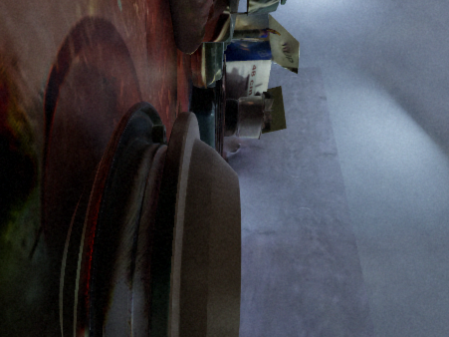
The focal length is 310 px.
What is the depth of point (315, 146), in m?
0.910
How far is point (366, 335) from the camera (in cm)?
65.3
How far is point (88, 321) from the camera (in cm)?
9.6
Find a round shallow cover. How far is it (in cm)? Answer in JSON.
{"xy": [204, 206], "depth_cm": 12.6}
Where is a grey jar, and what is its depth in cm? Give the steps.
Location: (244, 116)
Edges: (247, 137), (249, 96)
Span in the image = √((249 − 247)² + (137 − 96)²) = 41 px
Actual span ≈ 9.3 cm
Depth = focal length × actual span / span in the image = 310 × 9.3 / 41 = 70.3 cm
